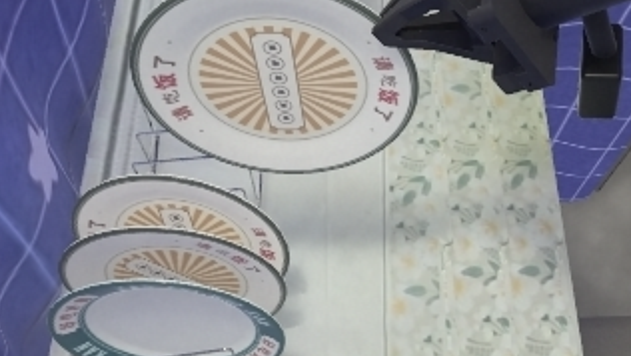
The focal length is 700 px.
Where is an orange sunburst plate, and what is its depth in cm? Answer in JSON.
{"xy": [304, 85], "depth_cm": 45.7}
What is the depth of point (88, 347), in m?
0.581
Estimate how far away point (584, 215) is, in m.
1.609
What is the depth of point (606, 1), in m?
0.332
